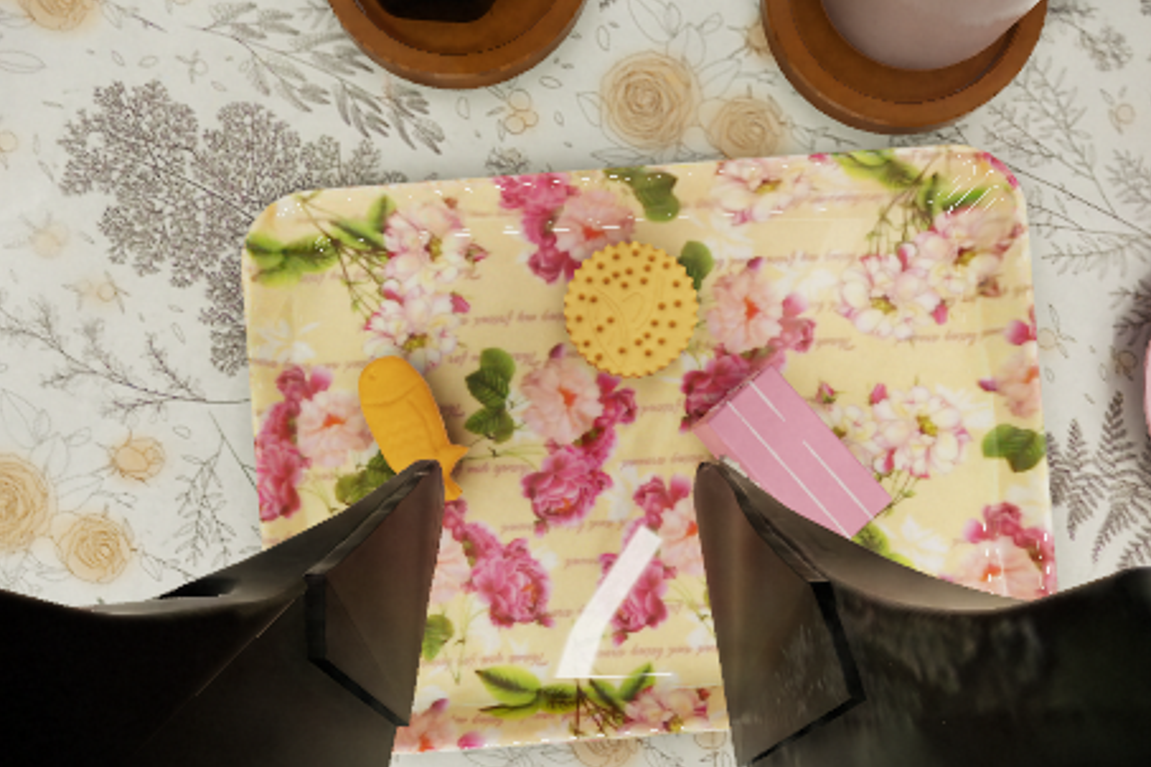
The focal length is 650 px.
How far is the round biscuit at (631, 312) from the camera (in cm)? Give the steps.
Actual size ≈ 5.2 cm
Endpoints: (631, 243), (631, 378)
Apparent size = 378 − 243 = 135 px
Depth = focal length × actual size / apparent size = 650 × 5.2 / 135 = 25.0 cm
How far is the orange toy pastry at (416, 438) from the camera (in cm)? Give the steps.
Actual size ≈ 6.0 cm
Endpoints: (370, 363), (454, 499)
Apparent size = √((454 − 370)² + (499 − 363)²) = 160 px
Depth = focal length × actual size / apparent size = 650 × 6.0 / 160 = 24.4 cm
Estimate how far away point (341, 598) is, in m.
0.090
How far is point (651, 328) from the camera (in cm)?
24.8
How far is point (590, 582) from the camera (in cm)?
25.8
